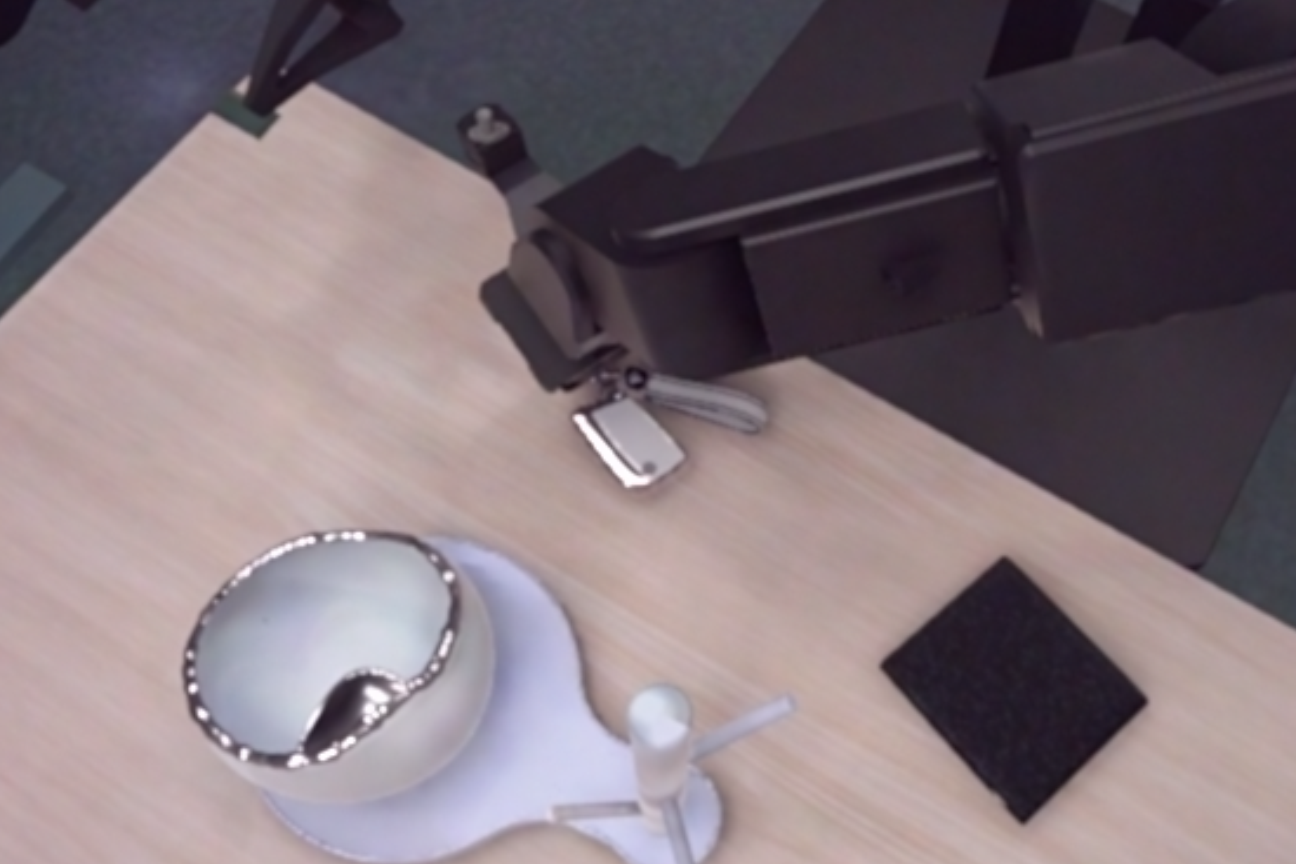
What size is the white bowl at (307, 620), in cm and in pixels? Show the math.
True size ≈ 13.5 cm
Edge pixels: (182, 666), (494, 666)
Size in the image = 494 - 182 = 312 px
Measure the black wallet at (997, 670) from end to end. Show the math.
True size ≈ 11.2 cm
Edge pixels: (940, 609), (1087, 765)
Size in the image = √((1087 - 940)² + (765 - 609)²) = 214 px
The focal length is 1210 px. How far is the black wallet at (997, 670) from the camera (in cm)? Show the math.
Depth = focal length × true size / size in the image = 1210 × 11.2 / 214 = 63.3 cm
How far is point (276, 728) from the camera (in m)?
0.591
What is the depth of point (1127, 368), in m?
1.142
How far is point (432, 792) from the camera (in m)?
0.606
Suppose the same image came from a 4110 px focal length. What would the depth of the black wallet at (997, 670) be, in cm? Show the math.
Depth = focal length × true size / size in the image = 4110 × 11.2 / 214 = 215.1 cm
